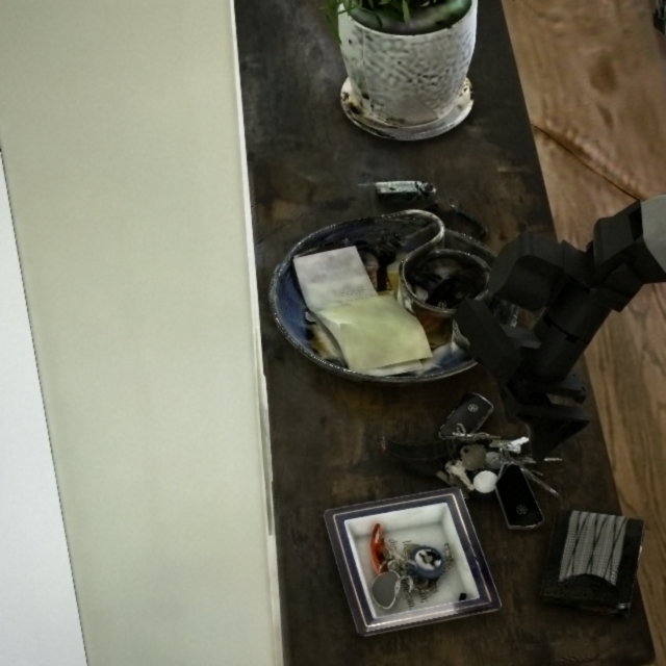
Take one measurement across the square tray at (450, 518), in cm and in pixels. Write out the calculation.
True size ≈ 14.4 cm
Opposite edges: (340, 574), (480, 546)
Size in the image = √((480 − 340)² + (574 − 546)²) = 143 px
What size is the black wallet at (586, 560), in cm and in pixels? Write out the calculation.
True size ≈ 9.1 cm
Opposite edges: (548, 553), (636, 570)
Size in the image = √((636 − 548)² + (570 − 553)²) = 90 px
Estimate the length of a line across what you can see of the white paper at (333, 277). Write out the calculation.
True size ≈ 8.0 cm
Opposite edges: (300, 286), (365, 269)
Size in the image = √((365 − 300)² + (286 − 269)²) = 67 px
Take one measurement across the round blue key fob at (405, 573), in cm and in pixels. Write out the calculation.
True size ≈ 8.4 cm
Opposite edges: (372, 595), (441, 551)
Size in the image = √((441 − 372)² + (595 − 551)²) = 82 px
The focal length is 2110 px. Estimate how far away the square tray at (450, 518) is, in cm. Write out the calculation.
Depth = focal length × true size ÷ size in the image = 2110 × 14.4 ÷ 143 = 212.5 cm
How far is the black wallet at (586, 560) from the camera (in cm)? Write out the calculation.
Depth = focal length × true size ÷ size in the image = 2110 × 9.1 ÷ 90 = 213.3 cm
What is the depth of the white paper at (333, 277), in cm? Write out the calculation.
Depth = focal length × true size ÷ size in the image = 2110 × 8.0 ÷ 67 = 251.9 cm
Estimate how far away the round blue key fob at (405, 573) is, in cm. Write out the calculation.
Depth = focal length × true size ÷ size in the image = 2110 × 8.4 ÷ 82 = 216.1 cm
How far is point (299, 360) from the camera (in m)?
2.338
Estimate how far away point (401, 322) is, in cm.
233.9
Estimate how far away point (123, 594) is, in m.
1.403
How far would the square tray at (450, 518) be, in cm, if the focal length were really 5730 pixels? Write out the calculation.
Depth = focal length × true size ÷ size in the image = 5730 × 14.4 ÷ 143 = 577.0 cm
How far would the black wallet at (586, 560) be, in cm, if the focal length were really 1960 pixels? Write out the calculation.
Depth = focal length × true size ÷ size in the image = 1960 × 9.1 ÷ 90 = 198.2 cm
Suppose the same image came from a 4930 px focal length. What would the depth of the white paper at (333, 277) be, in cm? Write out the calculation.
Depth = focal length × true size ÷ size in the image = 4930 × 8.0 ÷ 67 = 588.7 cm
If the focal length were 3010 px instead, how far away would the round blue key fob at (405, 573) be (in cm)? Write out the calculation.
Depth = focal length × true size ÷ size in the image = 3010 × 8.4 ÷ 82 = 308.3 cm
